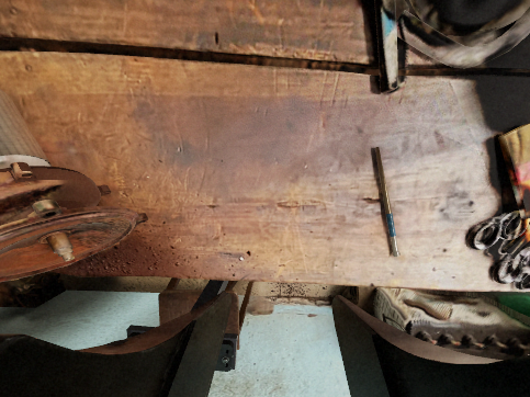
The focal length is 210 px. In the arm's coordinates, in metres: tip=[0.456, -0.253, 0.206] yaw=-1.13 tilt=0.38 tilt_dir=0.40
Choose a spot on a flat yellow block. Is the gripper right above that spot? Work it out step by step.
Flat yellow block: pixel (527, 199)
Where the gripper would land: (280, 215)
Offset right in the image: about 0.389 m
Offset up in the image: about 0.042 m
Image right, in the arm's axes = (cos(yaw), sin(yaw)) = (cos(-1.13), sin(-1.13)) = (0.427, -0.904)
Image up, in the arm's axes = (-sin(yaw), cos(yaw)) = (0.904, 0.427)
Move = offset right * image right + offset up * image up = 0.389 * (0.427, -0.904) + 0.042 * (0.904, 0.427) = (0.204, -0.334) m
Target = tip + move = (0.456, -0.253) + (0.204, -0.334) = (0.660, -0.587) m
Length of the move = sqrt(0.204^2 + (-0.334)^2) = 0.391 m
Lined up (within 0.02 m)? 0.391 >= 0.02, so no
